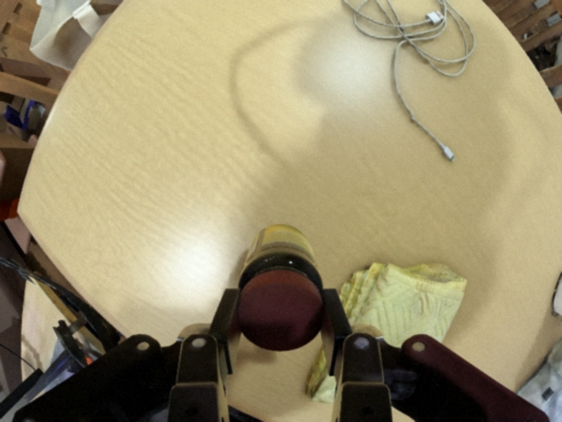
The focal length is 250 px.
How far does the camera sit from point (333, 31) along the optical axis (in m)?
0.219

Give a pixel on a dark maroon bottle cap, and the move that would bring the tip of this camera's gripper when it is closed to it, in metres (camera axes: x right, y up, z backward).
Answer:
(270, 316), offset (-0.004, 0.000, 0.013)

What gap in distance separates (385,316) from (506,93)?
346 millimetres

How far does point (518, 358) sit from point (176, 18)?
842 mm

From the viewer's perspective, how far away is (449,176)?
241 millimetres

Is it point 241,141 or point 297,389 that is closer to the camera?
point 241,141

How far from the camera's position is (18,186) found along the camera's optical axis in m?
0.827

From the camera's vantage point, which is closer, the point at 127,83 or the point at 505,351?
the point at 127,83

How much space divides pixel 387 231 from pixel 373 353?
8.22 inches

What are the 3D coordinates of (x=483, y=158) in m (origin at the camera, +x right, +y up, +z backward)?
(0.254, 0.066, -0.237)

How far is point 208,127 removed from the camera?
23.8cm

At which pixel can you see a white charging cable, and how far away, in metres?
[435,18], 0.202 metres

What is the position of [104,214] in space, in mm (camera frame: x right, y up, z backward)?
(-217, -4, -253)

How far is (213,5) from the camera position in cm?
21.4

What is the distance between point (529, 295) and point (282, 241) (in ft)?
1.565

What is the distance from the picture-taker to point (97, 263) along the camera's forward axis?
264 mm

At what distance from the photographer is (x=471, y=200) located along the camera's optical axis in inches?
9.64

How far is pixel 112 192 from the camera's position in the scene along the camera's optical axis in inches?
9.81

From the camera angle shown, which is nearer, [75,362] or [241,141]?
[241,141]
